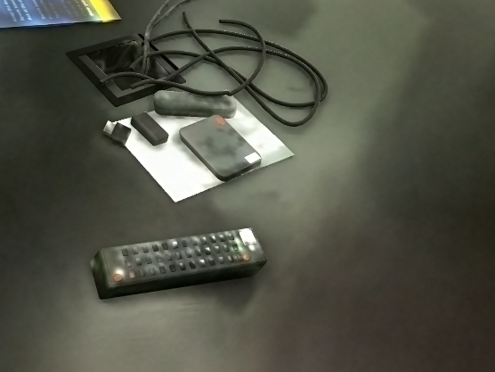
Question: Tell me how far into the scene the black remote control @ column 122, row 273 sits, measured from the camera. (Unit: cm)
Answer: 60.8cm

Question: How far should the jaws open to grab the black remote control @ column 122, row 273, in cm?
Answer: 4.8cm

Question: I'd like the real length of the black remote control @ column 122, row 273, please. (Unit: cm)
Answer: 17.3cm

Question: I want to know how far the dark grey cables @ column 263, row 42 is from the dark grey rounded bar @ column 214, row 104. (Unit: cm)
Answer: 20.0cm

